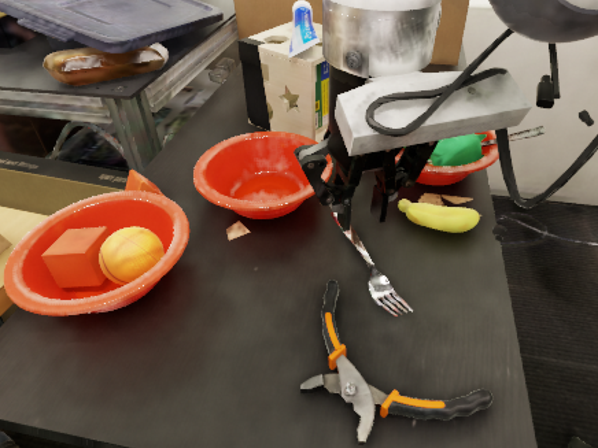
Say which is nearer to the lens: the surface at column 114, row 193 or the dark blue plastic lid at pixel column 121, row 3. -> the surface at column 114, row 193
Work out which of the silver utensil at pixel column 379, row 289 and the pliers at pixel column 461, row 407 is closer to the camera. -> the pliers
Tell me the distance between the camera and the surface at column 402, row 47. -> about 0.289 metres
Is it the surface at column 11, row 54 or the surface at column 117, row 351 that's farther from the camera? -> the surface at column 11, row 54
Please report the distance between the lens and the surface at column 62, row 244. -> about 0.455 metres
